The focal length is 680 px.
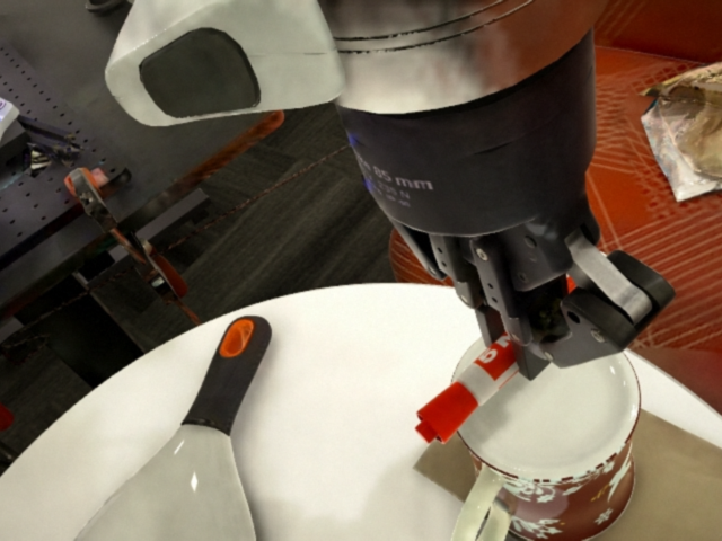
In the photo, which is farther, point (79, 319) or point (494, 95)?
point (79, 319)

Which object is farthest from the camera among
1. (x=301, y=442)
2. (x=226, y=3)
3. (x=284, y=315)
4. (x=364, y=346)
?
(x=284, y=315)

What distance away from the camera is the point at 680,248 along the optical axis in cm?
80.0

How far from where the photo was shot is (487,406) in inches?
13.66

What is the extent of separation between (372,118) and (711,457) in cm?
32.3

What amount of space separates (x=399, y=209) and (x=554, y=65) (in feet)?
0.20

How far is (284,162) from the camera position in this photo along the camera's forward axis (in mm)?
1833

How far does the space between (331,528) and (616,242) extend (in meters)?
0.56

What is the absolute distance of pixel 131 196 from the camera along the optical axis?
63.6 centimetres

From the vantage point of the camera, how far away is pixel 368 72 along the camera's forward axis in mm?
154

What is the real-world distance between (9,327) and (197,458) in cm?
138.5

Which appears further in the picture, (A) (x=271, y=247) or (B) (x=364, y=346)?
(A) (x=271, y=247)

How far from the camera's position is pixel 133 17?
0.18 meters

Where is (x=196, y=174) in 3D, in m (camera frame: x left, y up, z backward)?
(0.154, 0.090, -0.640)

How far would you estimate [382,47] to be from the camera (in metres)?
0.15

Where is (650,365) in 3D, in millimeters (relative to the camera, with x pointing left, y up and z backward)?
(-183, -60, -435)

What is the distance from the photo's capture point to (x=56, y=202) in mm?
642
